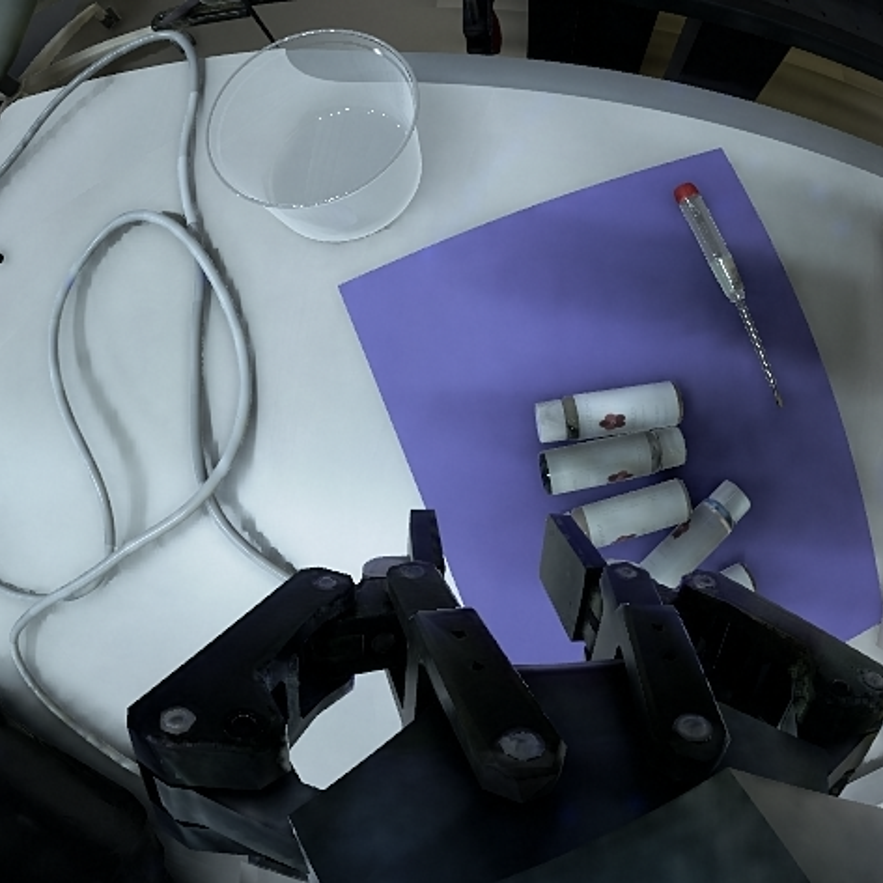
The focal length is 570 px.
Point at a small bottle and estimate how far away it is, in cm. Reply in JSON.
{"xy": [631, 460], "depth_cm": 27.1}
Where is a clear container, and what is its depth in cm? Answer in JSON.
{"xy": [316, 174], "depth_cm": 32.7}
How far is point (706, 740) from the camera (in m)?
0.061
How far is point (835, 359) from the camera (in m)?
0.268
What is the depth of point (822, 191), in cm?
26.6
